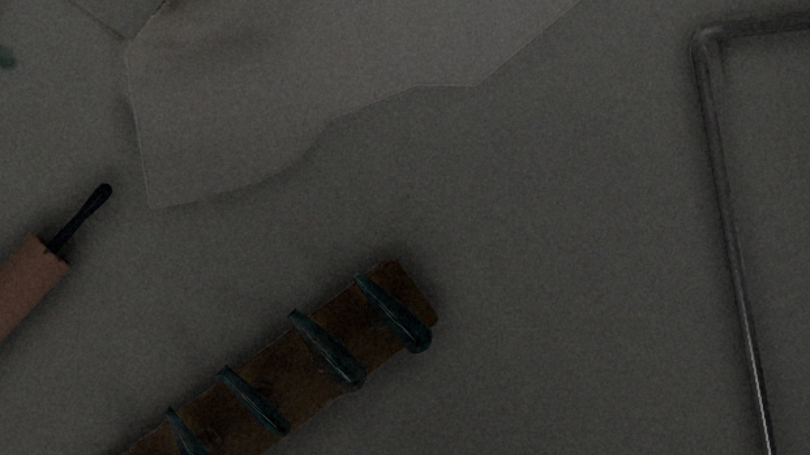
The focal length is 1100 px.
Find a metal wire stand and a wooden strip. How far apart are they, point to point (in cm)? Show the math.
Metal wire stand: at (742, 296), depth ≈ 33.3 cm
Wooden strip: at (300, 359), depth ≈ 32.1 cm
Offset across the image ≈ 13.5 cm
Depth offset = 33.3 - 32.1 = 1.2 cm
Straight-line distance = √(offset across the image² + depth offset²) = √(13.5² + 1.2²) = 13.6 cm
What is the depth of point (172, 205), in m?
0.331
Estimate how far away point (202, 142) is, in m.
0.334
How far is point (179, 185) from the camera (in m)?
0.332
